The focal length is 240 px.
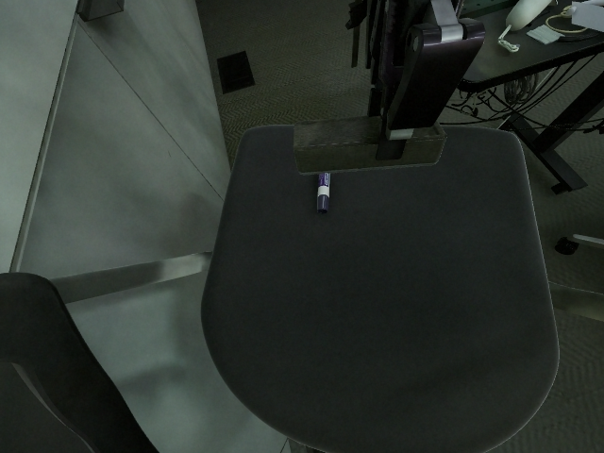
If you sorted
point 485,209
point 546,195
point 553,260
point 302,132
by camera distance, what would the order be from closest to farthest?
point 302,132 < point 485,209 < point 553,260 < point 546,195

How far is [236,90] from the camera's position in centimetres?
173.5

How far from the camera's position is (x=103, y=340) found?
30.3cm

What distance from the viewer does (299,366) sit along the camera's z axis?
299 millimetres

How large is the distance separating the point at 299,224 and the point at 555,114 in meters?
1.78

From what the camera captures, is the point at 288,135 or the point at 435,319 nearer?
the point at 435,319

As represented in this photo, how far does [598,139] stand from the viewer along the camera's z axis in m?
1.23

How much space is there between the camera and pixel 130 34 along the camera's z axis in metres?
0.67

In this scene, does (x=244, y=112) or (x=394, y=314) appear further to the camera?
(x=244, y=112)

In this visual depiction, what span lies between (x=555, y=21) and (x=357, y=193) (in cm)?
42.4

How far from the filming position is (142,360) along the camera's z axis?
0.35 meters

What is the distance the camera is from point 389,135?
17.8 cm

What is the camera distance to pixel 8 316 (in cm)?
14.1

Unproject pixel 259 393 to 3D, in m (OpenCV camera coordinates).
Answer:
(-0.052, 0.203, 0.295)

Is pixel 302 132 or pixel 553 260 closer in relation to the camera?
pixel 302 132

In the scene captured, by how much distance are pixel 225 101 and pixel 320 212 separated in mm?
1679

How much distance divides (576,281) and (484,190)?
1.07 metres

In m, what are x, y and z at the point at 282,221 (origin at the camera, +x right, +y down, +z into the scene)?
(-0.030, -0.008, 0.378)

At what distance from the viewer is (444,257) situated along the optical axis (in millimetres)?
327

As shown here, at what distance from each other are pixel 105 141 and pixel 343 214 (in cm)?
43.5

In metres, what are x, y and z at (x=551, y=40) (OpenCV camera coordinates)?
(0.381, -0.285, 0.370)

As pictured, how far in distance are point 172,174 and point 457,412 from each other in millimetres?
729

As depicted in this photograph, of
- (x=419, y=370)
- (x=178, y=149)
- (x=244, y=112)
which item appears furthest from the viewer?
(x=244, y=112)
